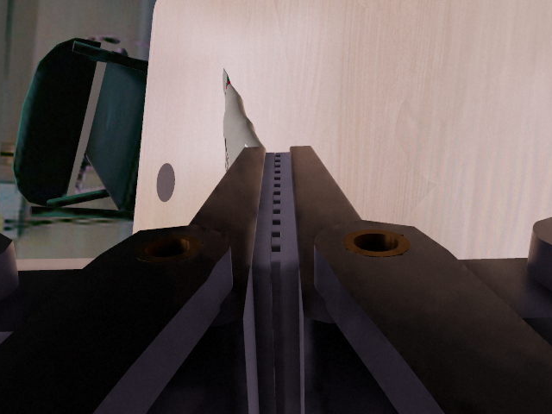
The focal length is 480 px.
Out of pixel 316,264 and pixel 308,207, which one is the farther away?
Pixel 308,207.

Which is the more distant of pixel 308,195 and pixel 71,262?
Pixel 71,262.

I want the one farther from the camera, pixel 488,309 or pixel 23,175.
Pixel 23,175.

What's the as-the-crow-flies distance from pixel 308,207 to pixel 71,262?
10.9 inches.

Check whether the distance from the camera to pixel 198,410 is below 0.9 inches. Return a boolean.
False

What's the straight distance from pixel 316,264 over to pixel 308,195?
1.1 inches.

